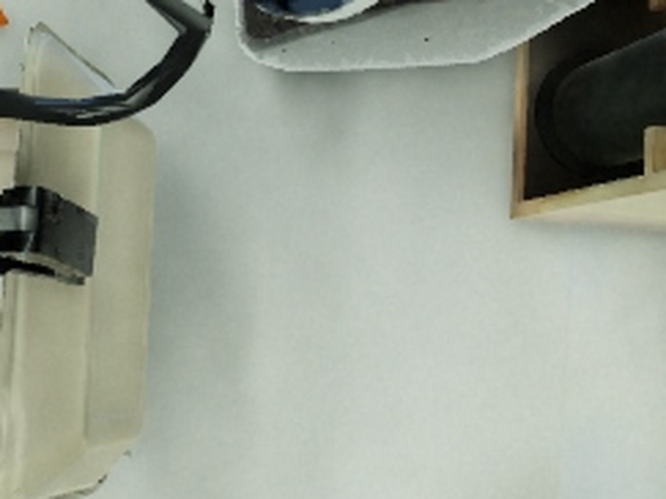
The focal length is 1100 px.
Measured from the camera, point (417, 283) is 734 mm away.
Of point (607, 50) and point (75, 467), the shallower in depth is point (75, 467).
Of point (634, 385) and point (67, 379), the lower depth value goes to point (67, 379).
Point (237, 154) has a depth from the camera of 707 mm.
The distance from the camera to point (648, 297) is 775 mm.
